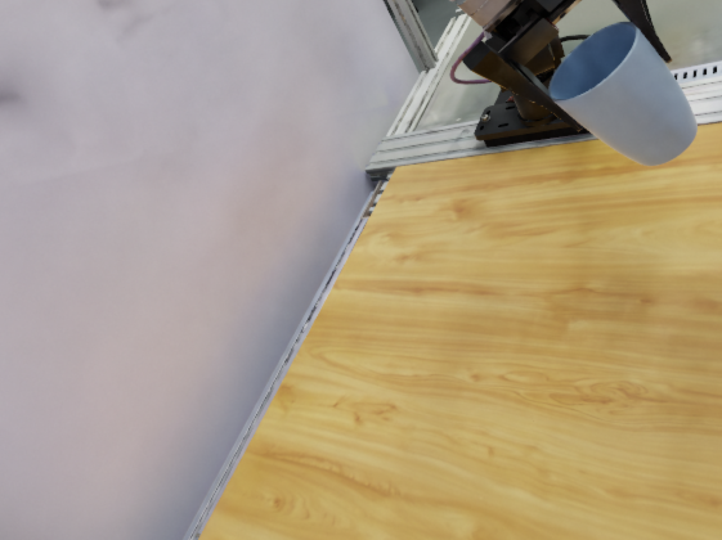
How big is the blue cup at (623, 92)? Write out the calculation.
True size ≈ 12.2 cm
Opposite edges: (577, 46), (683, 152)
Size in pixels = √((683 - 577)² + (152 - 46)²) = 150 px
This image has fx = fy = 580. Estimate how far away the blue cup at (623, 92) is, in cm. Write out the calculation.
Depth = focal length × true size / size in pixels = 580 × 12.2 / 150 = 47.2 cm
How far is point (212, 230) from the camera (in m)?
0.763
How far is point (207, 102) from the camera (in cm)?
76.4
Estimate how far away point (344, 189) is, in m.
0.979
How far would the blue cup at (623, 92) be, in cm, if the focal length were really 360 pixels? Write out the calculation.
Depth = focal length × true size / size in pixels = 360 × 12.2 / 150 = 29.3 cm
